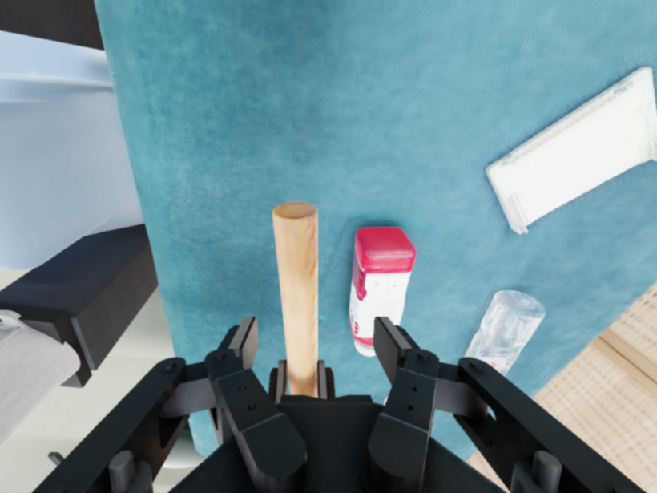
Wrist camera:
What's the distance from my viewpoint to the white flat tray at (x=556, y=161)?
approx. 30.3 centimetres
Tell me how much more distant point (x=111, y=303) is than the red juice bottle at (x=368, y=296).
approx. 13.9 centimetres
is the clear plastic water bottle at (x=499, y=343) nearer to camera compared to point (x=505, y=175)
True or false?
false
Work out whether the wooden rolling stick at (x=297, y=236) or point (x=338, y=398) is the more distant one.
the wooden rolling stick at (x=297, y=236)
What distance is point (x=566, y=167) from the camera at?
approx. 30.8 centimetres
